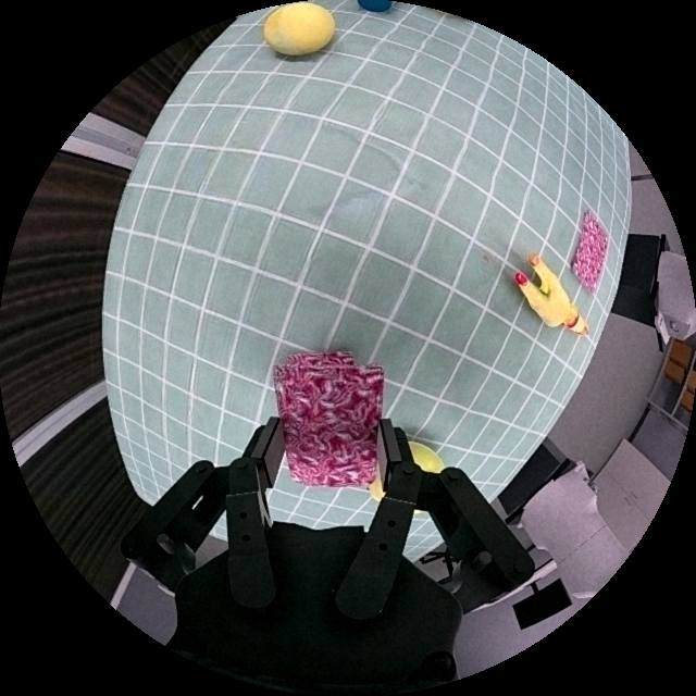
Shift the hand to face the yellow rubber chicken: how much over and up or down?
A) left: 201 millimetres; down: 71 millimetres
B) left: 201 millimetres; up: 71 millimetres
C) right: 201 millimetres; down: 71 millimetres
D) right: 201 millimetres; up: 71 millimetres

D)

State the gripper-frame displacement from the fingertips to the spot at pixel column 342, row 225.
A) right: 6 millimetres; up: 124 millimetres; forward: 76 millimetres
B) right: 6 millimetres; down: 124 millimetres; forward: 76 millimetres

A)

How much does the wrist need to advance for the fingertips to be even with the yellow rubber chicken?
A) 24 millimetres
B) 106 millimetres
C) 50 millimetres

C)

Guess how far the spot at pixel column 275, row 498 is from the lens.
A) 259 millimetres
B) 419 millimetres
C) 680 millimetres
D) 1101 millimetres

A)

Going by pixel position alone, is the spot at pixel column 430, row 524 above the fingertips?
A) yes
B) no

B)

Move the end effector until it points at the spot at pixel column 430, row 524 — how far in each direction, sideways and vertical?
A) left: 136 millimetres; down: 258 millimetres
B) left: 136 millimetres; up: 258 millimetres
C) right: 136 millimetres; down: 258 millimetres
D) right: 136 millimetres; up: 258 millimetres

C)

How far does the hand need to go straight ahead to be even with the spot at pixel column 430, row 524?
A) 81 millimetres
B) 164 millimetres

A)

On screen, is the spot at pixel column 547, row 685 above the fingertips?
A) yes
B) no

B)

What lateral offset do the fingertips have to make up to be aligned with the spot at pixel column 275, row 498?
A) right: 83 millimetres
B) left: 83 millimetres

B)

